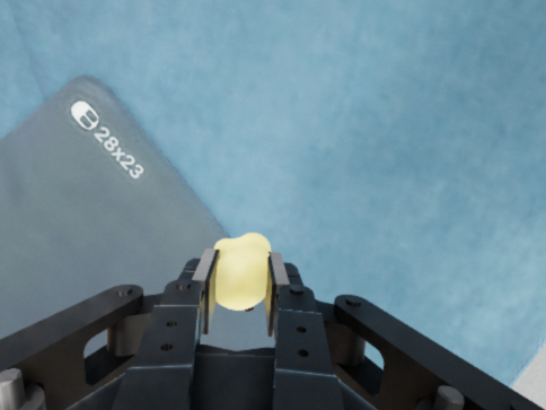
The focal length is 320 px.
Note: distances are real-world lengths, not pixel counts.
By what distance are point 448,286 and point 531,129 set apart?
14.8 cm

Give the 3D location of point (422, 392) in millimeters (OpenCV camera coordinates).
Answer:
(36, 46, 79)

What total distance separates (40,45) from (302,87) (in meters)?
0.205

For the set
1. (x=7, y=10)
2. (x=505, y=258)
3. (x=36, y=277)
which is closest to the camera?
(x=7, y=10)

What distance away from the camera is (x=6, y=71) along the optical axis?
0.240 meters

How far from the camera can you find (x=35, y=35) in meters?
0.236

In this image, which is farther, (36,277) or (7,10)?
(36,277)

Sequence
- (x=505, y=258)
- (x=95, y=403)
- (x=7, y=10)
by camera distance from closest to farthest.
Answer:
(x=95, y=403), (x=7, y=10), (x=505, y=258)

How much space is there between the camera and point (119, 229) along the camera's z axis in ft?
0.884

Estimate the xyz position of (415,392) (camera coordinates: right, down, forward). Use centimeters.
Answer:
(3.5, 4.6, 8.1)

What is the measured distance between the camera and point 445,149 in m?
0.273

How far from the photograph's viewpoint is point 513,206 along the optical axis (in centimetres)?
28.8

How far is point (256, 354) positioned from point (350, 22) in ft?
0.823

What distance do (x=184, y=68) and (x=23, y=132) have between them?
141 millimetres

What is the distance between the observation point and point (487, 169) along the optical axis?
11.00 inches

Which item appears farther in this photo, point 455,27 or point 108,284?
point 108,284

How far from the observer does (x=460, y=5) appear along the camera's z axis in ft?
0.820

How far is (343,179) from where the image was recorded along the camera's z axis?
0.274 metres

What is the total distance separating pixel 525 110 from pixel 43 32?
0.382 m

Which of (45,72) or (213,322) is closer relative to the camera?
(45,72)

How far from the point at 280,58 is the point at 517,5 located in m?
0.181

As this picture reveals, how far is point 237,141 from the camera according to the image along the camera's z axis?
0.859ft

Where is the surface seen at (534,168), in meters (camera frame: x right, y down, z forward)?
(0.218, -0.030, 0.281)
